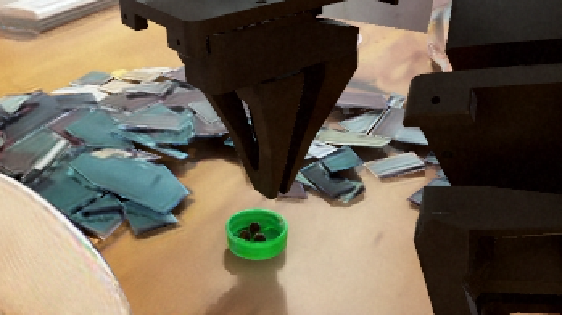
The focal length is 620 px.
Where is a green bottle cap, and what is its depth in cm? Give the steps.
Position in the image: (271, 248)
Edges: (227, 234), (287, 234)
Apparent size = 287 - 227 = 60 px
Real size: about 2.9 cm
Distance from the camera = focal length * real size / apparent size = 620 * 2.9 / 60 = 30.0 cm
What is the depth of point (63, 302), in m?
0.170
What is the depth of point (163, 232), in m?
0.306
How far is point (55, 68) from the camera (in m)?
0.519
